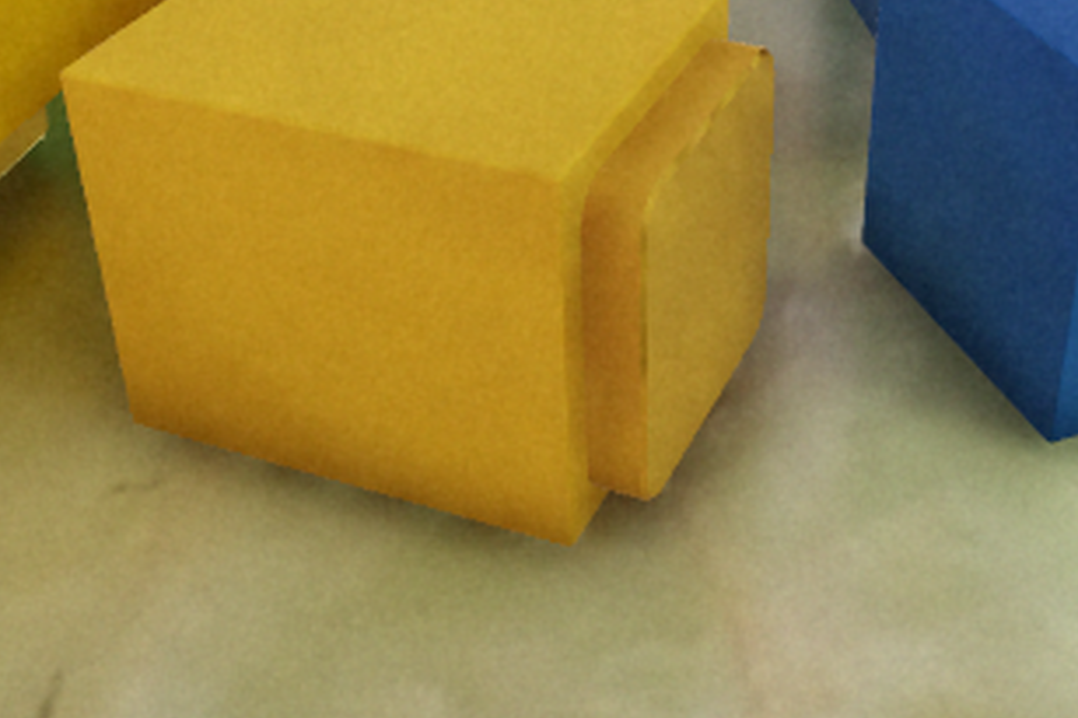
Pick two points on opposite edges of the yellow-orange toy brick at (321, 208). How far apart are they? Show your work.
True size ~ 5.2 cm
Edge pixels: (81, 169), (766, 283)
Apparent size = sqrt((766 - 81)**2 + (283 - 169)**2) = 694 px
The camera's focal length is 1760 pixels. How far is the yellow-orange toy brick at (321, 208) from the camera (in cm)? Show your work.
Depth = focal length * true size / apparent size = 1760 * 5.2 / 694 = 13.2 cm
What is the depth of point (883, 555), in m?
0.13
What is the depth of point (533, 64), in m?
0.12
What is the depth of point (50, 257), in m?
0.16
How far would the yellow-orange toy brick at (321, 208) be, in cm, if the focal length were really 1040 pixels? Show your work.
Depth = focal length * true size / apparent size = 1040 * 5.2 / 694 = 7.8 cm
